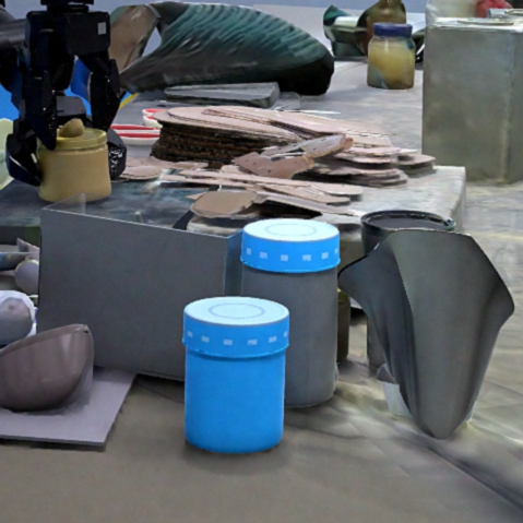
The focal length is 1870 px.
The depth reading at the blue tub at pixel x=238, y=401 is 1.53 m.
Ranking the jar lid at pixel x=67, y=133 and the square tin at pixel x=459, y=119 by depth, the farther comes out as the square tin.
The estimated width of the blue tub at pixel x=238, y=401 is 0.08 m.
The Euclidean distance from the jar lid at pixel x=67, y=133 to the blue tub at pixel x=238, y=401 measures 0.82 m.
